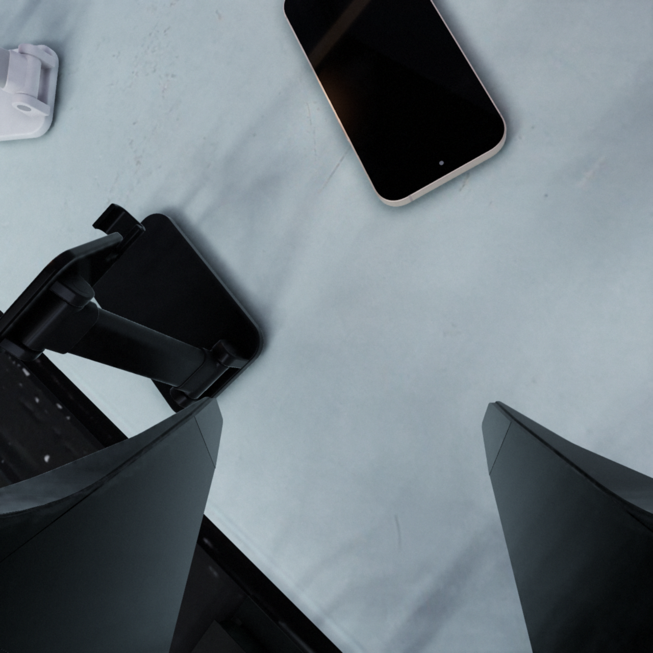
Operator: Is the black folding phone stand at x=167, y=304 at a distance of less than 46 cm from the tips of the gripper fingers?
Robot: Yes.
Operator: how far till the fingertips are even with the spot at pixel x=55, y=430
Give it in cm. Round it.
Robot: 9 cm.
Operator: Quick check: fingertips to the gold edged phone at x=408, y=47, along the approach axis, how far (cm)? Round it.
Robot: 22 cm.
Operator: Side of the gold edged phone at x=408, y=47 with respect to the end effector: left or right?
Robot: Right.
Operator: How far away from the viewer does the spot at pixel x=426, y=27 sit (cm)? Round it.
Robot: 28 cm.
Operator: Is the spot at pixel x=221, y=377 leftwards compared to the claw?
Robot: Yes.
